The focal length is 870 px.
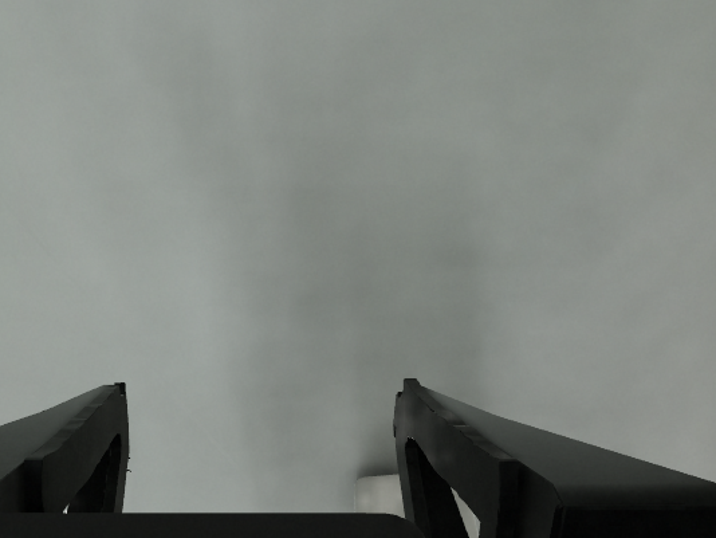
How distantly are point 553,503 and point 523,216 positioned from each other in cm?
14.3

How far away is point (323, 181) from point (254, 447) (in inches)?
3.58

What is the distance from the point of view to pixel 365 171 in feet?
0.768

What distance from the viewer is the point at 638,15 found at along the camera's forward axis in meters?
0.220

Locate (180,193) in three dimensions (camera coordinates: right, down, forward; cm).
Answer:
(-4.9, -2.1, 23.4)

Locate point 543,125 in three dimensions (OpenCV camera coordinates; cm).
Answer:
(4.7, -3.7, 23.1)

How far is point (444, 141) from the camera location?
231 mm

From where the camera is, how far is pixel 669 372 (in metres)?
0.264

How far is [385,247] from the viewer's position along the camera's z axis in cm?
24.4

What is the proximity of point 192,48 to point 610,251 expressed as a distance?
0.125m

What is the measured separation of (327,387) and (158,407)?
0.174 ft

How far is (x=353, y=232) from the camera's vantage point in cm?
24.1

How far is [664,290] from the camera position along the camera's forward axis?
253 millimetres

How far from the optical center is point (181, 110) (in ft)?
0.737

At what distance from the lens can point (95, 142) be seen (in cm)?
22.7

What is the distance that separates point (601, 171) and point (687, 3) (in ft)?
0.145

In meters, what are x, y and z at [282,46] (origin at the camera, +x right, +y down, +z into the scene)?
(-0.019, -0.056, 0.219)
